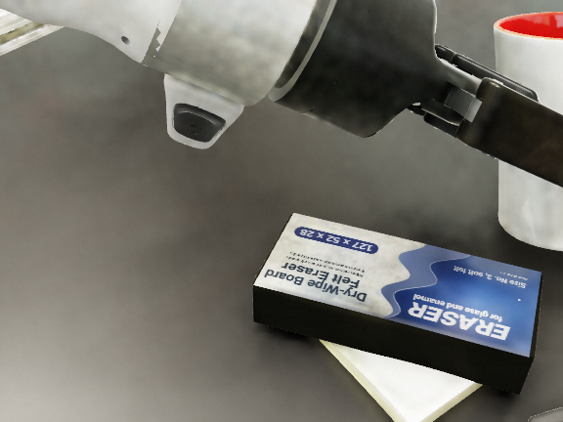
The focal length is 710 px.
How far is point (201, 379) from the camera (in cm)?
32.5
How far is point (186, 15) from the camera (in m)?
0.258
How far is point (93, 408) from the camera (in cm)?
31.0
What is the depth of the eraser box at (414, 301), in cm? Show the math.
Actual size ≈ 12.7 cm
Endpoints: (263, 260), (537, 335)
Size in the image = √((537 - 263)² + (335 - 260)²) = 284 px
Distance = focal length · actual size / size in the image = 710 · 12.7 / 284 = 31.8 cm
